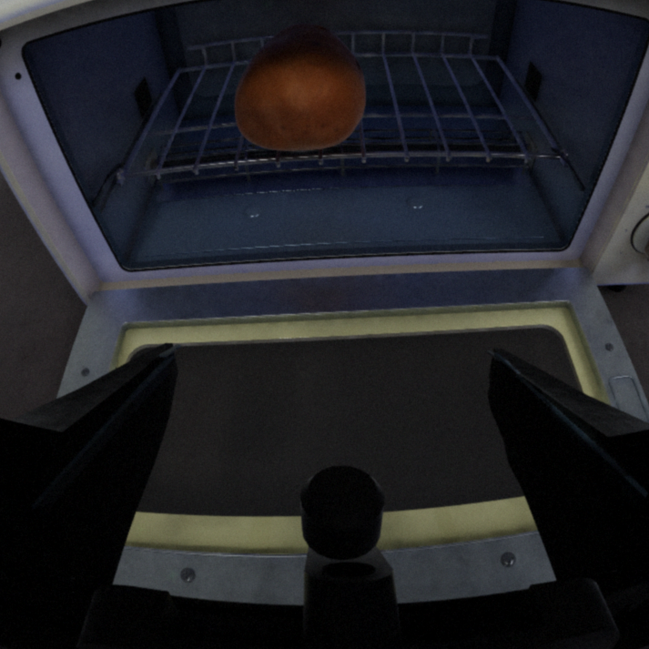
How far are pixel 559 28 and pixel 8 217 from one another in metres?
0.472

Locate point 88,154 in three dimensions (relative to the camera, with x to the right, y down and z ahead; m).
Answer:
(-0.127, -0.088, 0.220)

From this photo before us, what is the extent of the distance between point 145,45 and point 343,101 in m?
0.184

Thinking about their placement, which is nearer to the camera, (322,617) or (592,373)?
(322,617)

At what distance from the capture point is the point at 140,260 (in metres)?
0.269

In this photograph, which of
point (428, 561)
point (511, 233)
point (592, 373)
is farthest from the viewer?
point (511, 233)

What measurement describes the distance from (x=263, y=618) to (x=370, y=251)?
21.4 centimetres

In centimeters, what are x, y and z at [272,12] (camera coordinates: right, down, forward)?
(-4.2, -22.0, 28.4)

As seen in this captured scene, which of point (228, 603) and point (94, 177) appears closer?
point (228, 603)

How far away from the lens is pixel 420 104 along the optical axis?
1.150ft

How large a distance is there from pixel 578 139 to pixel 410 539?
0.222 m

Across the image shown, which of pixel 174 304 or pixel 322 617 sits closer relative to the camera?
pixel 322 617

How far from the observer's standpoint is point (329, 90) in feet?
0.614

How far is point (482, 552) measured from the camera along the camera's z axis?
154 millimetres

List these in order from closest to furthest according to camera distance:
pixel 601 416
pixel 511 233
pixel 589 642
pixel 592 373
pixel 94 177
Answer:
1. pixel 589 642
2. pixel 601 416
3. pixel 592 373
4. pixel 94 177
5. pixel 511 233

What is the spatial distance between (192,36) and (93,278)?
0.192 meters

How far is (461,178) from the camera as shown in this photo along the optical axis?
11.41 inches

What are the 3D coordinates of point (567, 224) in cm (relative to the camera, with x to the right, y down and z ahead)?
(14.4, -5.9, 25.0)

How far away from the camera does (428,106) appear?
347mm

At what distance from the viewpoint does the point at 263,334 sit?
0.760ft

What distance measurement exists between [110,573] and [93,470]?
2.8 cm

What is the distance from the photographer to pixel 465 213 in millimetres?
272

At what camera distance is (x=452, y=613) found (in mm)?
50
